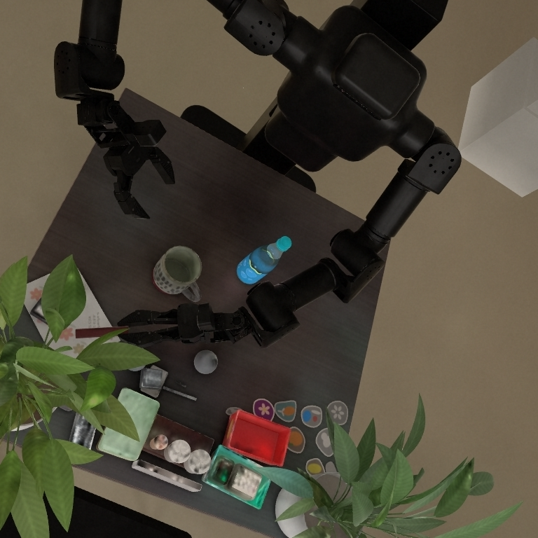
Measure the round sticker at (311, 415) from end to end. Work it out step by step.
True size ≈ 5.4 cm
Endpoints: (311, 405), (311, 427)
Size in the image = 427 - 405 = 22 px
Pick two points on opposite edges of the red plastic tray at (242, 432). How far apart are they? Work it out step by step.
True size ≈ 15.2 cm
Endpoints: (227, 427), (286, 448)
Size in the image = √((286 - 227)² + (448 - 427)²) = 63 px
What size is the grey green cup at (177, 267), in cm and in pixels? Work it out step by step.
True size ≈ 11.9 cm
Endpoints: (177, 246), (177, 293)
Size in the image = 293 - 246 = 47 px
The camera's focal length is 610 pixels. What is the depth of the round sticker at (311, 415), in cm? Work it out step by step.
Distance from the camera = focal length · true size / size in the image = 610 · 5.4 / 22 = 149.7 cm
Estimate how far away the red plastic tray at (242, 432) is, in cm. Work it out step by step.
Distance from the camera = focal length · true size / size in the image = 610 · 15.2 / 63 = 147.2 cm
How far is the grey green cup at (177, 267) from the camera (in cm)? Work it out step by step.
Distance from the camera = focal length · true size / size in the image = 610 · 11.9 / 47 = 154.4 cm
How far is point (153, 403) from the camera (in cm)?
136.4
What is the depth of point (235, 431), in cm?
146.7
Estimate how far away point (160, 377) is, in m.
1.401
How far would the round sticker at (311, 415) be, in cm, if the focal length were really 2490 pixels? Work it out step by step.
Distance from the camera = focal length · true size / size in the image = 2490 · 5.4 / 22 = 611.2 cm
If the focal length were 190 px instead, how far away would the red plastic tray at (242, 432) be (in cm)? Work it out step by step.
Distance from the camera = focal length · true size / size in the image = 190 · 15.2 / 63 = 45.8 cm
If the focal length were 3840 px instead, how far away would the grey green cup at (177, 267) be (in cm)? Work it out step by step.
Distance from the camera = focal length · true size / size in the image = 3840 · 11.9 / 47 = 972.3 cm
